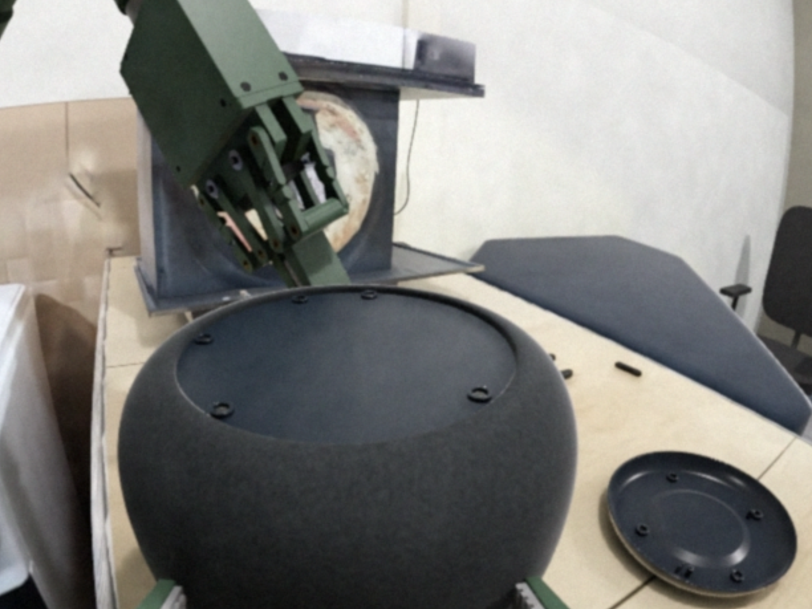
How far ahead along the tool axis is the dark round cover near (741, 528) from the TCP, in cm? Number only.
11

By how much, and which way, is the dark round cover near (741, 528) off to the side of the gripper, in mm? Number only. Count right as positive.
270

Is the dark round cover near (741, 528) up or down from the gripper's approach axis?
down

